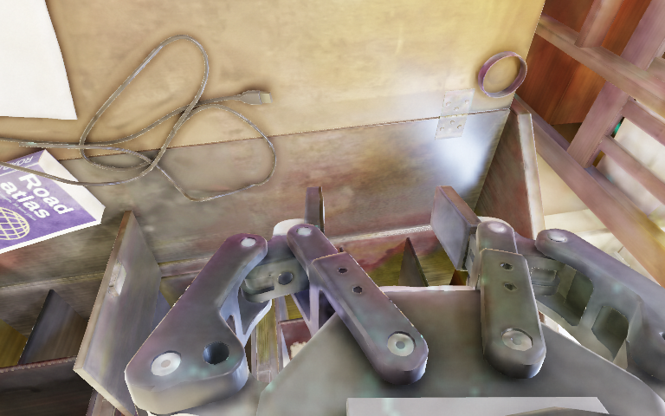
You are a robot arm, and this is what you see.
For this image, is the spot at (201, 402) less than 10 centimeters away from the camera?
yes
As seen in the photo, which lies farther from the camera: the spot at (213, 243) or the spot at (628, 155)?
the spot at (628, 155)
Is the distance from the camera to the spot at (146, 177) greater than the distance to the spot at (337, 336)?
yes
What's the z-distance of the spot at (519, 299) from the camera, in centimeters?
around 8.9 centimeters
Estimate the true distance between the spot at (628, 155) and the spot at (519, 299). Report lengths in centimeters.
around 104.5 centimeters
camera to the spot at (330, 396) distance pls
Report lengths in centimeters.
around 7.3 centimeters
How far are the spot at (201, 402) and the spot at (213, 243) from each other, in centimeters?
around 54.7 centimeters
